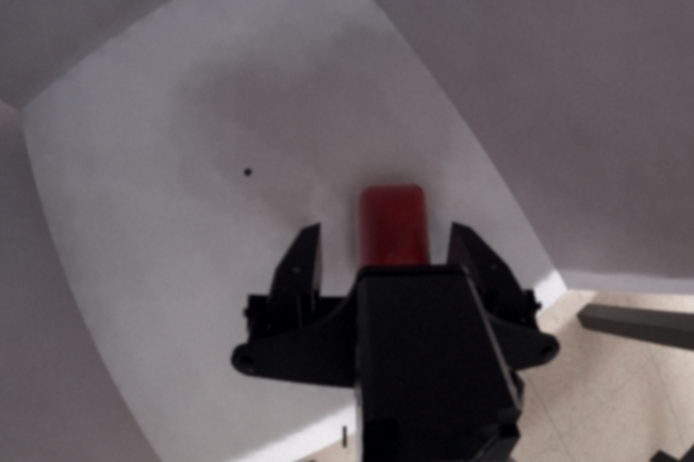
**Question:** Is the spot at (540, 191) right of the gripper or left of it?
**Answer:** right

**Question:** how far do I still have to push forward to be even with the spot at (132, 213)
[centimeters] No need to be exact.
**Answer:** approx. 3 centimeters

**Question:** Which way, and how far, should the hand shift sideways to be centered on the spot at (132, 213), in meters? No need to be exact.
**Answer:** left by 0.13 meters

